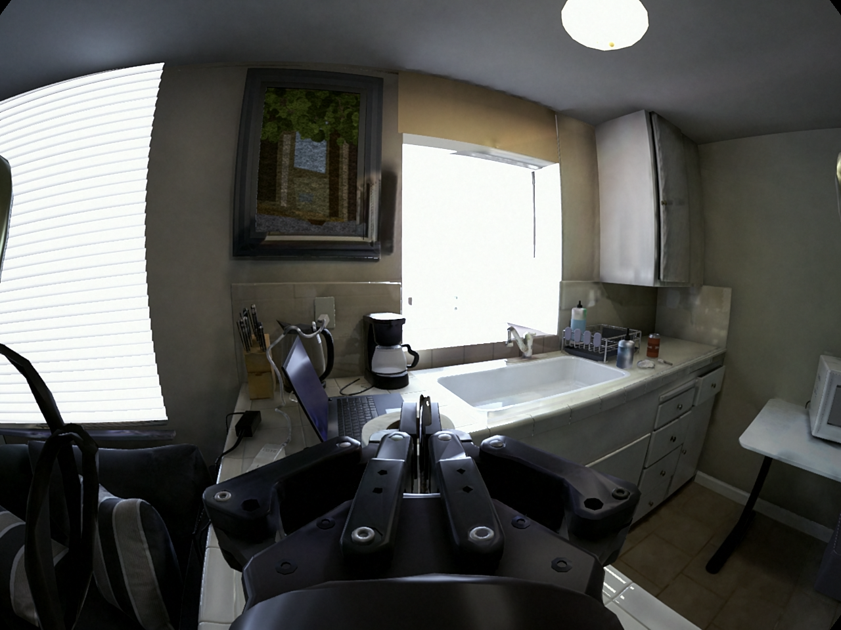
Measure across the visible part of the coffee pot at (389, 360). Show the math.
Physical span ≈ 17.8 cm
Edges: (371, 361), (419, 358)
Span in the image = √((419 − 371)² + (361 − 358)²) = 48 px
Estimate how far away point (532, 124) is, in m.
1.529
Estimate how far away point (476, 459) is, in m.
0.117
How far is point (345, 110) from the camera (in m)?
1.207
